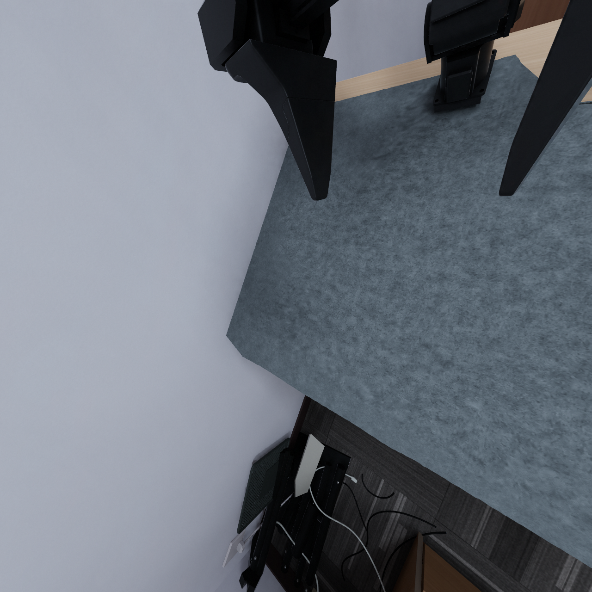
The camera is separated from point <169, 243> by 40.0 cm.
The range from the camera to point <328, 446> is 112.4 cm.
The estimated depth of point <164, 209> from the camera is 37.7 cm.
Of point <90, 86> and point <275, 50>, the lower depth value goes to point <275, 50>.
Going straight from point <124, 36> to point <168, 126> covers 9.4 cm.
